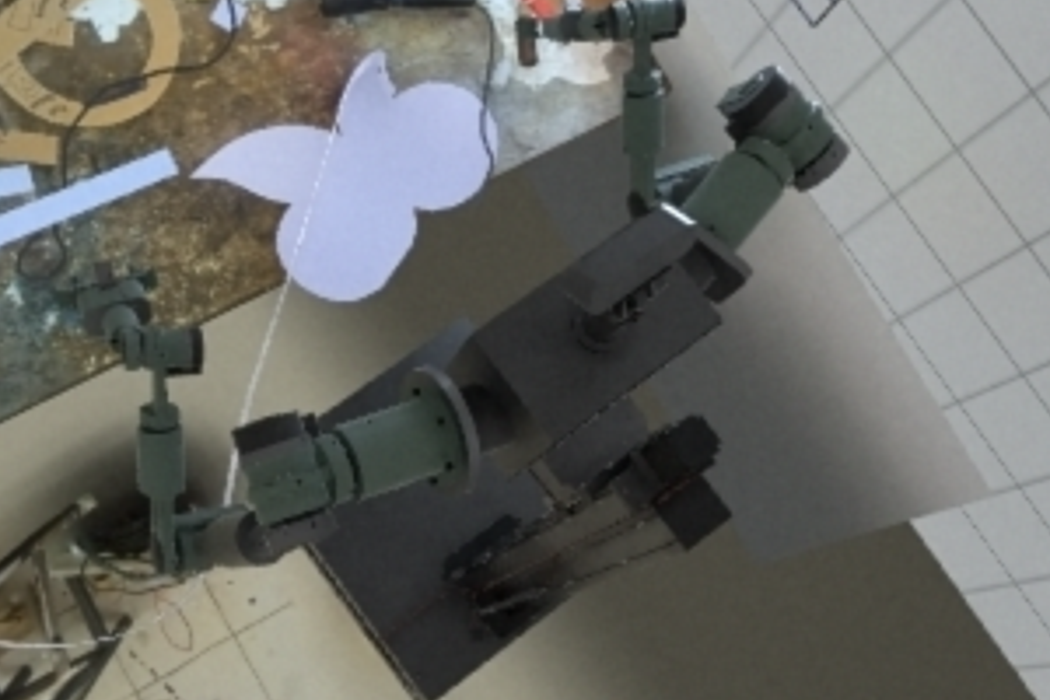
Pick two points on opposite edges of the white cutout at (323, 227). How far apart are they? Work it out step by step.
Physical span ≈ 35.4 cm
Edge pixels: (236, 140), (380, 284)
Span in pixels = √((380 − 236)² + (284 − 140)²) = 204 px
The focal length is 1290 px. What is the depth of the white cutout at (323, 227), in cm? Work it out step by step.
Depth = focal length × physical span ÷ span in pixels = 1290 × 35.4 ÷ 204 = 223.9 cm
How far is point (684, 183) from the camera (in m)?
2.016
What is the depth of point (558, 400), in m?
1.526
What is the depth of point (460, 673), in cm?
247.4
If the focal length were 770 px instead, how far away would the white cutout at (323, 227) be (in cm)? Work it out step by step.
Depth = focal length × physical span ÷ span in pixels = 770 × 35.4 ÷ 204 = 133.6 cm
